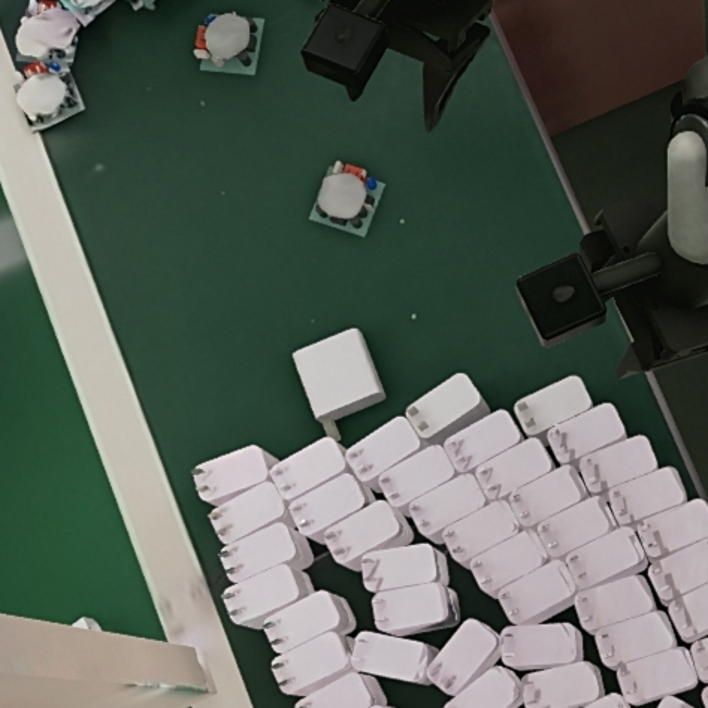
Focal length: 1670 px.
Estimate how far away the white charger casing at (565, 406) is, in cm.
114.4
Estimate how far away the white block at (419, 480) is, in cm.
115.1
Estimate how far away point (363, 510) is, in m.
1.147
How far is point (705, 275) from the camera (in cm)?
97.4
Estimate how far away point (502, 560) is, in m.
1.132
